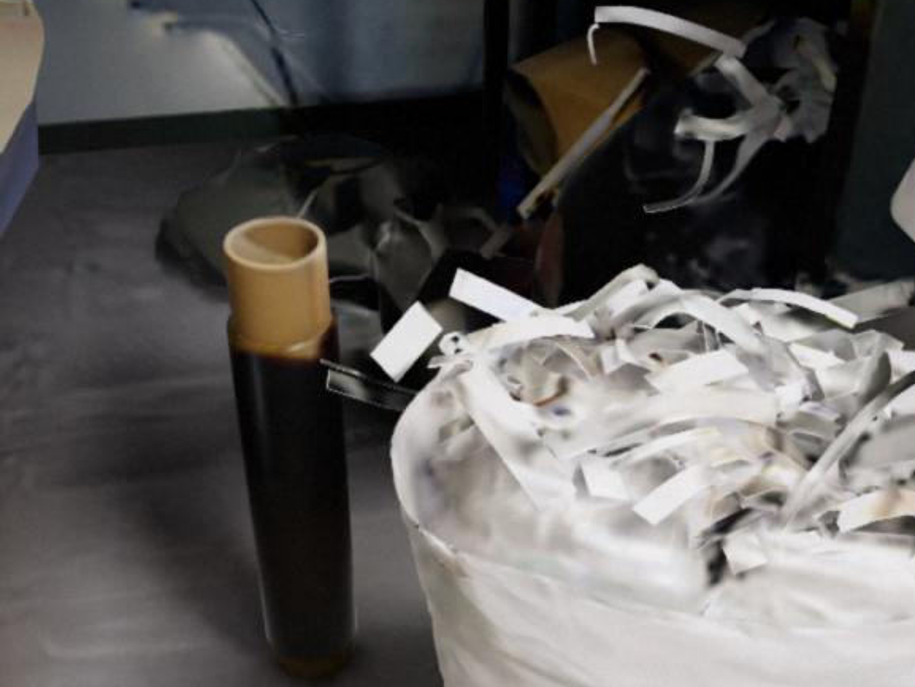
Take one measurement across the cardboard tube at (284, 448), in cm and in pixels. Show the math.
Real span ≈ 10.1 cm
Endpoints: (242, 452), (345, 444)
Apparent span = √((345 - 242)² + (452 - 444)²) = 103 px
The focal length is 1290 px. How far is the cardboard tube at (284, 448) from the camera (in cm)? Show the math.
Distance from the camera = focal length · real span / apparent span = 1290 · 10.1 / 103 = 126.5 cm
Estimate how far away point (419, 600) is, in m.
1.575
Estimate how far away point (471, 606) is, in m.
0.772
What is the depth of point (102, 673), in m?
1.472
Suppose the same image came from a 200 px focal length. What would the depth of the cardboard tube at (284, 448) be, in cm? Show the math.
Distance from the camera = focal length · real span / apparent span = 200 · 10.1 / 103 = 19.6 cm
